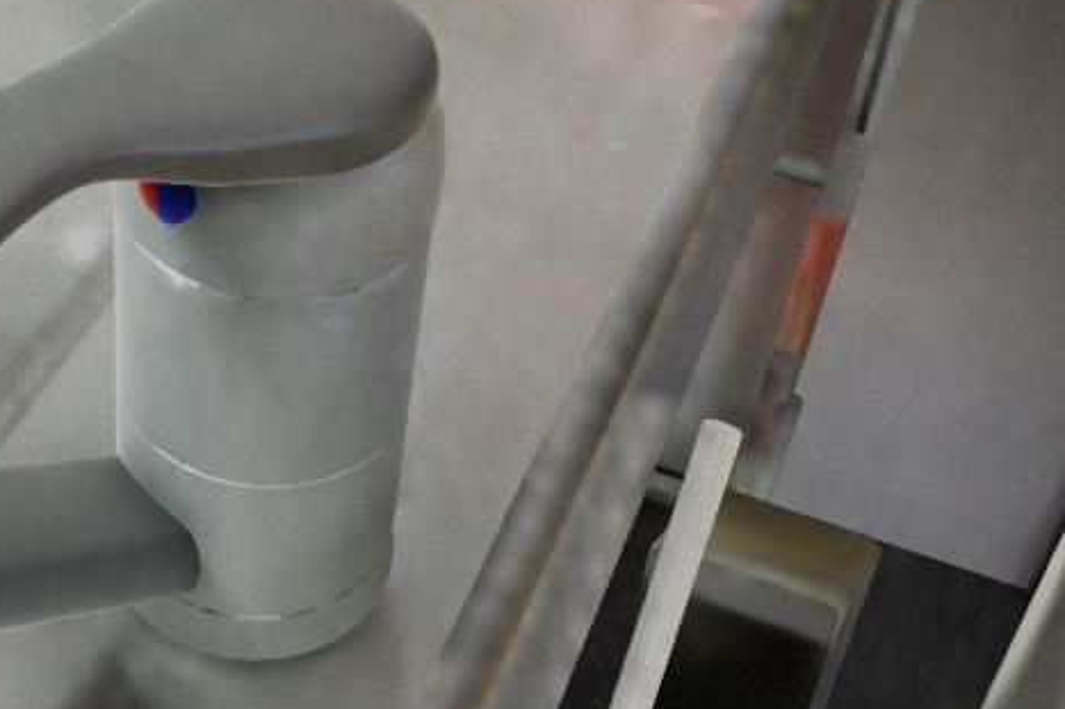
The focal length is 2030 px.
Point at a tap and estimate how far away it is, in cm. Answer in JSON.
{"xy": [256, 343], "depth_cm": 26.4}
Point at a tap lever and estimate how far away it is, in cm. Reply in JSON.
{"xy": [288, 30], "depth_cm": 25.1}
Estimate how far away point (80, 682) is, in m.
0.302
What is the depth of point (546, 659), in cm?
28.7
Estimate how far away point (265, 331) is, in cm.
26.3
